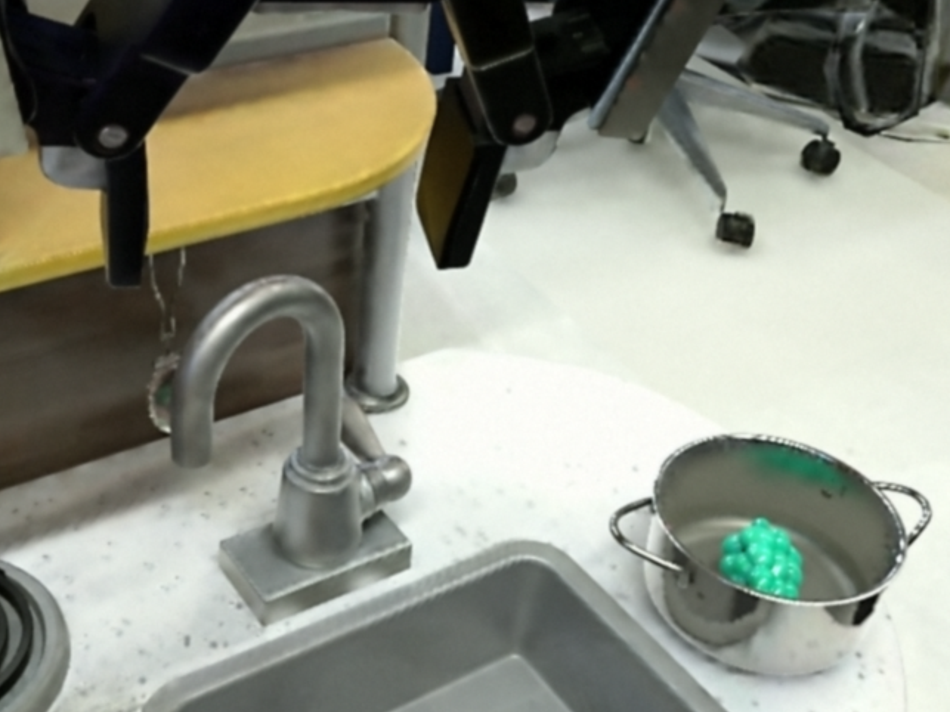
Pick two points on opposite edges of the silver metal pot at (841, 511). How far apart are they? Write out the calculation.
Real span ~ 12.4 cm
Opposite edges: (653, 481), (877, 609)
Span in the image = sqrt((877 - 653)**2 + (609 - 481)**2) = 258 px
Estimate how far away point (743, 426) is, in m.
1.80
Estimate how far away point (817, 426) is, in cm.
181.3
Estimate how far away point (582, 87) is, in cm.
25.5
